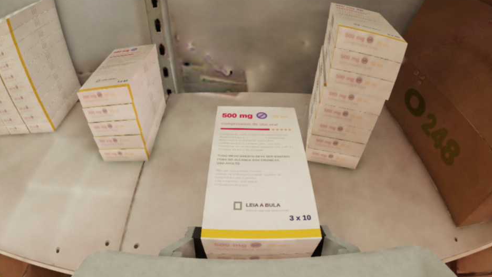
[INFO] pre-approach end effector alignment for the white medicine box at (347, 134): Right: 11.2 cm, up: 5.0 cm
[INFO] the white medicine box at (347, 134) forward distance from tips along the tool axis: 12.2 cm
